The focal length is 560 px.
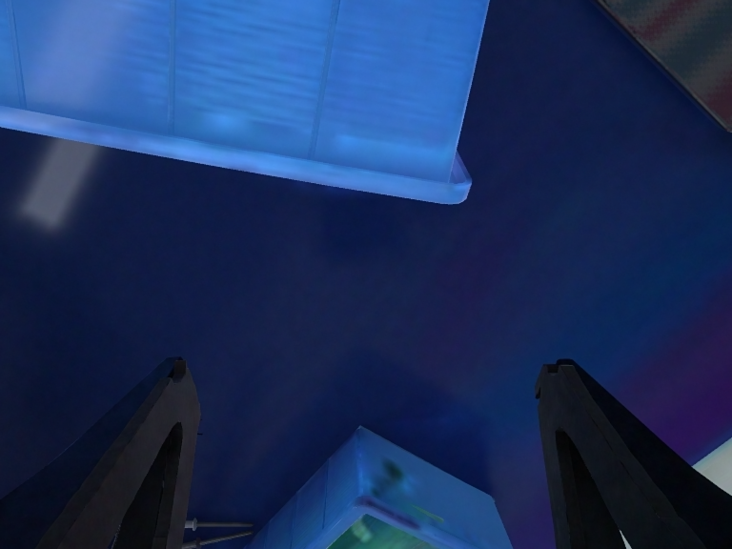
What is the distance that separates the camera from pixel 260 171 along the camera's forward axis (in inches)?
4.30

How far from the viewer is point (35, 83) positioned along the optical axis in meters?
0.104

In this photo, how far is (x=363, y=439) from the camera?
256 mm

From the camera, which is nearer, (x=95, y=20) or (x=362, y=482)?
(x=95, y=20)

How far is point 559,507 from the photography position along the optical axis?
106 millimetres

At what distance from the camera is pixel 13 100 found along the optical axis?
0.106 meters

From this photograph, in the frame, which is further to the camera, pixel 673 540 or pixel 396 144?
pixel 396 144

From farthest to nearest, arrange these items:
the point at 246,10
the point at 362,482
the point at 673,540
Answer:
the point at 362,482, the point at 246,10, the point at 673,540

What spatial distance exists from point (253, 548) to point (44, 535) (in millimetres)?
250

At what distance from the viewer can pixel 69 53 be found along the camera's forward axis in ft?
0.333

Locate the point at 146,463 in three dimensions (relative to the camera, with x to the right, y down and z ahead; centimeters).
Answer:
(-3.5, 3.0, 9.1)

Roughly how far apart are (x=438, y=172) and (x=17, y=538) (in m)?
0.090

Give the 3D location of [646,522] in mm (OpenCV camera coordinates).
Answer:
(37, 32, 74)

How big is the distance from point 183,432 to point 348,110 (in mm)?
69

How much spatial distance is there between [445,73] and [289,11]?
0.030 m

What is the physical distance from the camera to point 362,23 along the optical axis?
0.100 meters

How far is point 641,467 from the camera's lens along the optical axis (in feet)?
0.261
